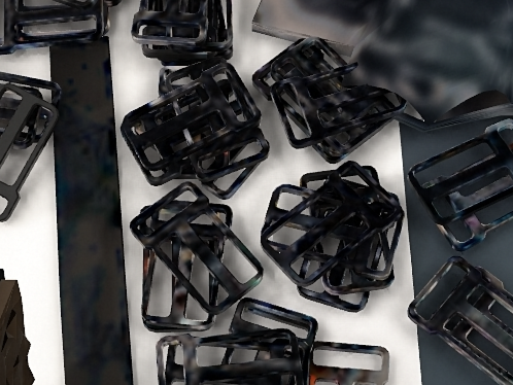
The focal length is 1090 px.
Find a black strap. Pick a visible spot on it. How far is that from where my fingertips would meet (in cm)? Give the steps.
Where the fingertips would meet: pixel (317, 353), depth ≈ 14.9 cm
Black strap: pixel (75, 70), depth ≈ 31.4 cm
Forward = object depth − fingertip depth = 31.4 − 14.9 = 16.5 cm
Right of the fingertips ≈ -6.3 cm
Down from the fingertips ≈ -5.6 cm
Distance = √(forward² + right² + down²) = √(16.5² + (-6.3)² + (-5.6)²) = 18.5 cm
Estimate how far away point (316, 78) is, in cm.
30.4
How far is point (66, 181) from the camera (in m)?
0.30
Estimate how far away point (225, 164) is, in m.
0.30
